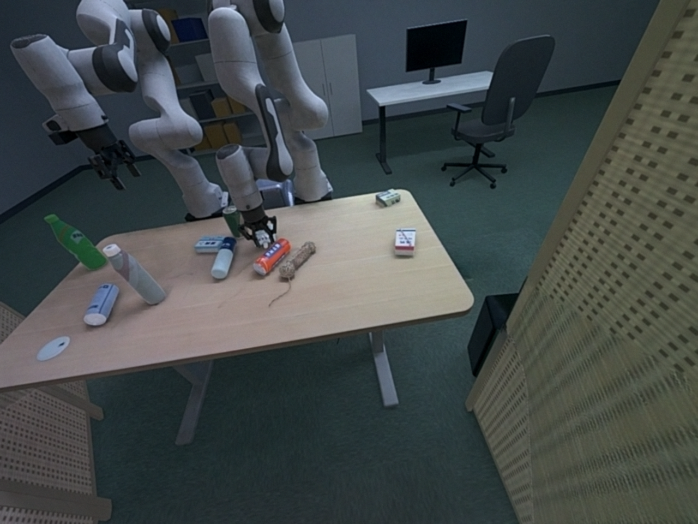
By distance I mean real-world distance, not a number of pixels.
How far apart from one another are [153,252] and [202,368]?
687 mm

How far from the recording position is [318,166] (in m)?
1.127

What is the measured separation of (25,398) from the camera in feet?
3.330

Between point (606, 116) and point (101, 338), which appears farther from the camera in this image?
point (101, 338)

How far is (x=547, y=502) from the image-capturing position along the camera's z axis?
684mm

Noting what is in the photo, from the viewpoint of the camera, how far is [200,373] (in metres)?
1.370

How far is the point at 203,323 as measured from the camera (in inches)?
29.75

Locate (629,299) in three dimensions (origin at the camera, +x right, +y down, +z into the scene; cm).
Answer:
(43.9, 5.9, 41.4)

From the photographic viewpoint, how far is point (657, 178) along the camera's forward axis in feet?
1.165

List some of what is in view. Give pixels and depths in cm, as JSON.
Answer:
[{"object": "orange red drink can", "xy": [277, 252], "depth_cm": 89.1}, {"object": "grey-green bottle", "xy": [127, 266], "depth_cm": 73.7}, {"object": "green bottle", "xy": [89, 257], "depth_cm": 97.3}, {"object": "light blue can", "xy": [107, 292], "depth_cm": 83.6}]

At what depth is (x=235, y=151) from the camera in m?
0.738

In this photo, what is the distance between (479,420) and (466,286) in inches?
26.93

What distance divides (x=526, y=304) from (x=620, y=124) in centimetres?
42.0

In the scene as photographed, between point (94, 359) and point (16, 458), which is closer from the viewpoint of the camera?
point (94, 359)

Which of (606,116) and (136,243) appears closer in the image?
(606,116)

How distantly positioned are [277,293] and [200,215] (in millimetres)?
655

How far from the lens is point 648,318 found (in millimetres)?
391

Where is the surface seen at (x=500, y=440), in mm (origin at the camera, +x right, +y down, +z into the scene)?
(519, 611, 907)
